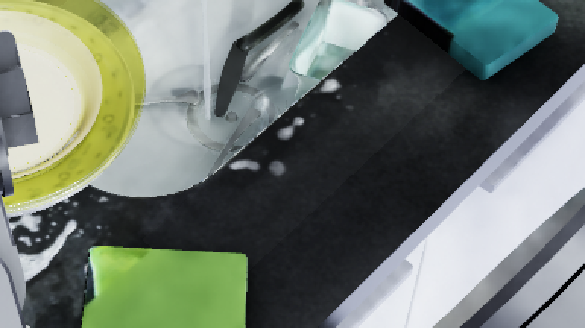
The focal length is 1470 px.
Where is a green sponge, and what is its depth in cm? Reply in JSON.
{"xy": [123, 302], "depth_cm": 100.9}
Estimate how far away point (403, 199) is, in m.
1.084
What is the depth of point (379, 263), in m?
1.049
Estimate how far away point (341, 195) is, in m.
1.087
